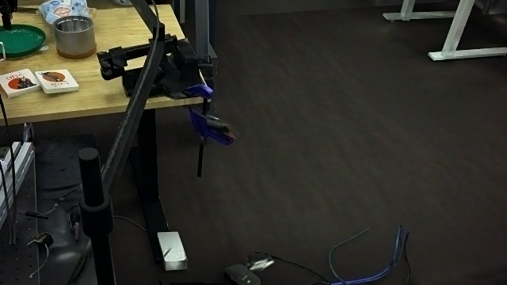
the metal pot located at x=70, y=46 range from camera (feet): 5
